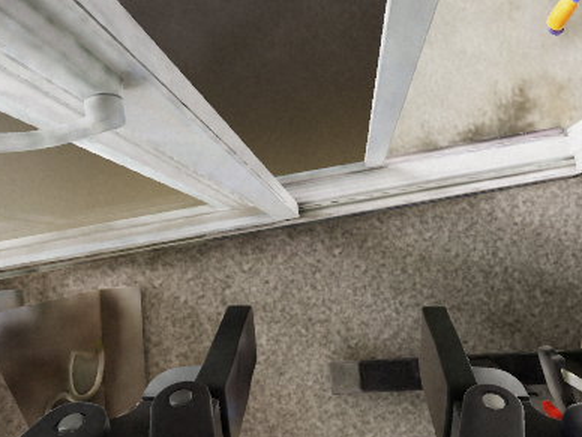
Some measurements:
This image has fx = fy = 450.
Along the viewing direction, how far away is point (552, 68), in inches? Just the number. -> 49.3
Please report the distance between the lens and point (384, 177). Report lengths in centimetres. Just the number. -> 117.2
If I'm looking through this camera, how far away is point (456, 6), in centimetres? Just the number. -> 130.9
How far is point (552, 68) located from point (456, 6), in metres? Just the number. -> 0.335
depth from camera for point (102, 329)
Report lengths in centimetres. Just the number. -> 105.4
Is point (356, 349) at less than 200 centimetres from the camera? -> yes
